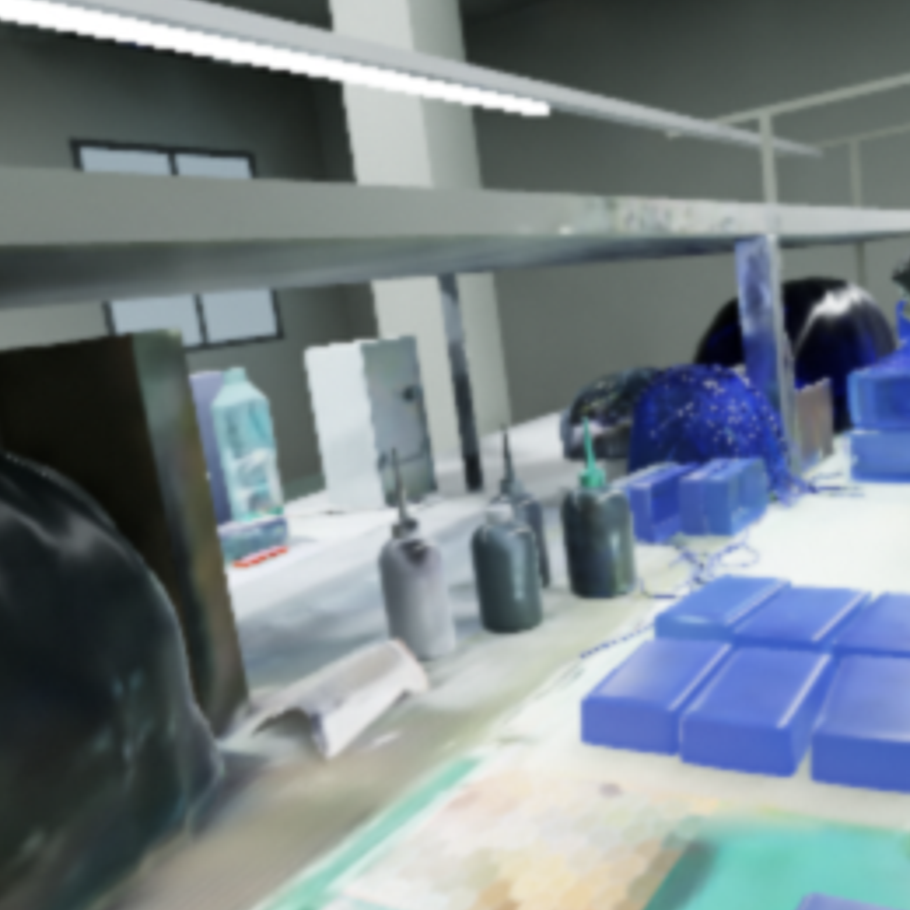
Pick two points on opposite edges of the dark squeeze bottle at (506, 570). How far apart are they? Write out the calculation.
Actual size ≈ 10.8 cm
Opposite edges: (500, 525), (515, 633)
Size in the image = sqrt((515 - 500)^2 + (633 - 525)^2) = 109 px
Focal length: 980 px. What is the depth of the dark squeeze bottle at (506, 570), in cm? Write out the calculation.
Distance from the camera = focal length * actual size / size in the image = 980 * 10.8 / 109 = 97.1 cm
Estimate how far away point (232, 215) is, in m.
0.554
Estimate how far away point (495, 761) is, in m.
0.710
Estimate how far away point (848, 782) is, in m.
0.607
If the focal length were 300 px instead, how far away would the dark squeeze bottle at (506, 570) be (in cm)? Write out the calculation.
Distance from the camera = focal length * actual size / size in the image = 300 * 10.8 / 109 = 29.7 cm
